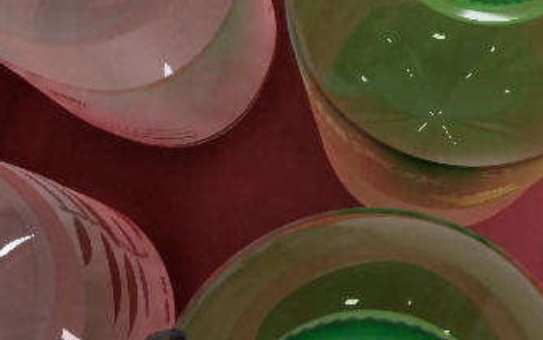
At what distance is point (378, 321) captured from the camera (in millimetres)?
118

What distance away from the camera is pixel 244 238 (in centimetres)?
35.2

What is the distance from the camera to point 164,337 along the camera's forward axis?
0.405 ft

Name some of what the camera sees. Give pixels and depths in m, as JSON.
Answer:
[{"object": "bottle", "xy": [170, 10], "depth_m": 0.228}]

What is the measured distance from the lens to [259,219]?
1.155 ft

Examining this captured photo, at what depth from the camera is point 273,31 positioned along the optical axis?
33.5cm

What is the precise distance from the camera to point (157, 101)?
10.98 inches

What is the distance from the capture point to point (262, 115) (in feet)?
1.167

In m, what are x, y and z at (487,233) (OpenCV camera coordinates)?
(0.060, 0.018, 0.346)

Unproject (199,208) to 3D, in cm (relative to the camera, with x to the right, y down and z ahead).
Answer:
(-2.0, 1.0, 35.4)

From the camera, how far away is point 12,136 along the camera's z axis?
361mm
